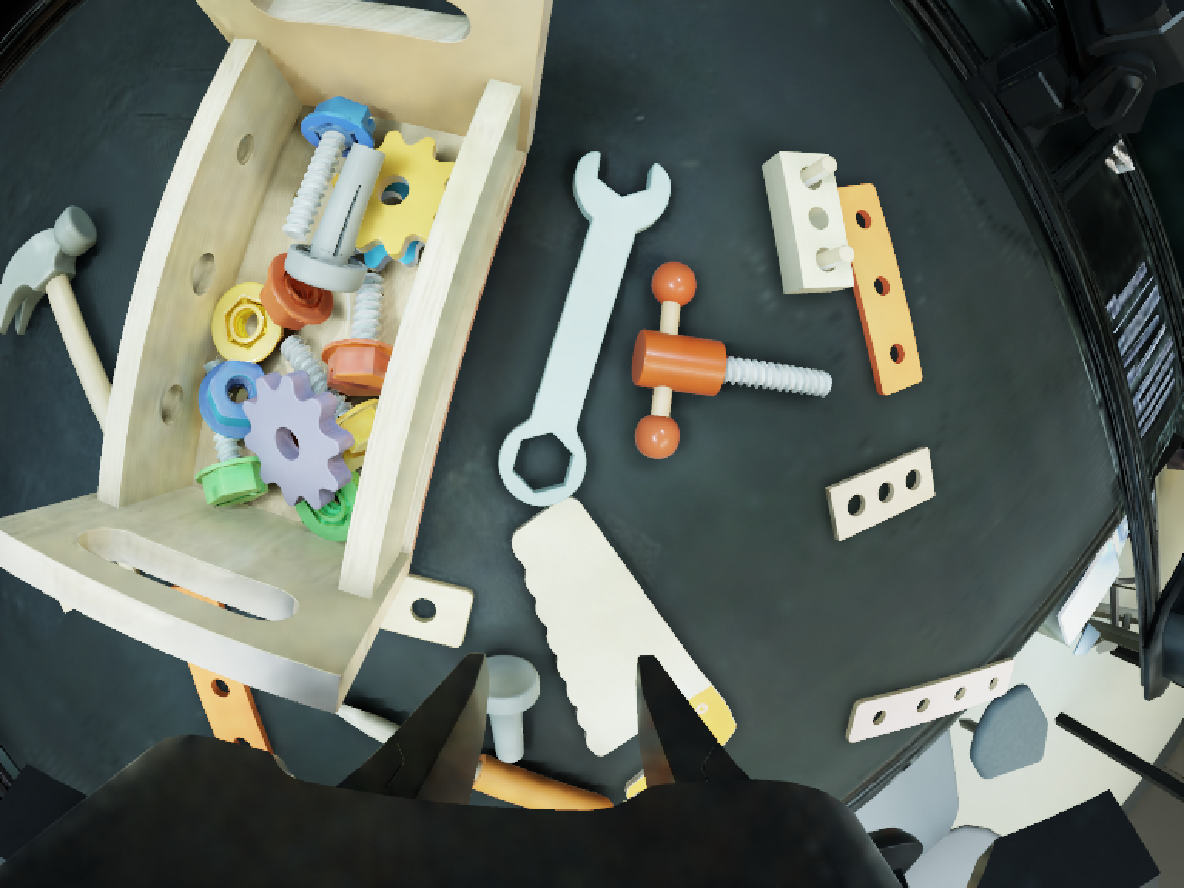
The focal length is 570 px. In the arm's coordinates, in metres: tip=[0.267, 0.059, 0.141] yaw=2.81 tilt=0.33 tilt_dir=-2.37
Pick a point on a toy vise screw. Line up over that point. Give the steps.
Toy vise screw: pixel (692, 364)
Going straight down, the gripper lands at: (533, 540)
Gap right in the image ~ 0.065 m
Gap up in the image ~ 0.077 m
Image right, in the arm's axes = (cos(yaw), sin(yaw)) = (cos(2.81), sin(2.81)) = (-0.946, 0.326)
Image up, in the arm's axes = (-sin(yaw), cos(yaw)) = (-0.326, -0.946)
Move = gap right * image right + gap up * image up = 0.065 * (-0.946, 0.326) + 0.077 * (-0.326, -0.946) = (-0.087, -0.052) m
Goal = tip + move = (0.267, 0.059) + (-0.087, -0.052) = (0.180, 0.007) m
Length of the move = sqrt((-0.087)**2 + (-0.052)**2) = 0.101 m
Lined up to begin with (within 0.02 m)? 0.101 >= 0.02, so no
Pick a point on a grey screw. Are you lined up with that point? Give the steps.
Grey screw: pixel (346, 210)
Going straight down, the gripper lands at: (533, 540)
Gap right in the image ~ -0.073 m
Gap up in the image ~ 0.135 m
Image right, in the arm's axes = (cos(yaw), sin(yaw)) = (cos(2.81), sin(2.81)) = (-0.946, 0.326)
Image up, in the arm's axes = (-sin(yaw), cos(yaw)) = (-0.326, -0.946)
Move = gap right * image right + gap up * image up = -0.073 * (-0.946, 0.326) + 0.135 * (-0.326, -0.946) = (0.025, -0.152) m
Goal = tip + move = (0.267, 0.059) + (0.025, -0.152) = (0.292, -0.093) m
Length of the move = sqrt(0.025**2 + (-0.152)**2) = 0.154 m
Lined up (within 0.02 m)? 0.154 >= 0.02, so no
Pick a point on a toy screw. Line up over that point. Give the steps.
Toy screw: pixel (509, 672)
Going straight down, the gripper lands at: (533, 540)
Gap right in the image ~ -0.013 m
Gap up in the image ~ -0.060 m
Image right, in the arm's axes = (cos(yaw), sin(yaw)) = (cos(2.81), sin(2.81)) = (-0.946, 0.326)
Image up, in the arm's axes = (-sin(yaw), cos(yaw)) = (-0.326, -0.946)
Move = gap right * image right + gap up * image up = -0.013 * (-0.946, 0.326) + (-0.060) * (-0.326, -0.946) = (0.032, 0.053) m
Goal = tip + move = (0.267, 0.059) + (0.032, 0.053) = (0.299, 0.112) m
Length of the move = sqrt(0.032**2 + 0.053**2) = 0.062 m
Lined up to begin with (within 0.02 m)? 0.062 >= 0.02, so no
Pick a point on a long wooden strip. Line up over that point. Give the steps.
Long wooden strip: pixel (891, 719)
Going straight down, the gripper lands at: (533, 540)
Gap right in the image ~ 0.217 m
Gap up in the image ~ -0.134 m
Image right, in the arm's axes = (cos(yaw), sin(yaw)) = (cos(2.81), sin(2.81)) = (-0.946, 0.326)
Image up, in the arm's axes = (-sin(yaw), cos(yaw)) = (-0.326, -0.946)
Move = gap right * image right + gap up * image up = 0.217 * (-0.946, 0.326) + (-0.134) * (-0.326, -0.946) = (-0.162, 0.198) m
Goal = tip + move = (0.267, 0.059) + (-0.162, 0.198) = (0.105, 0.257) m
Length of the move = sqrt((-0.162)**2 + 0.198**2) = 0.256 m
Lined up to begin with (within 0.02 m)? 0.256 >= 0.02, so no
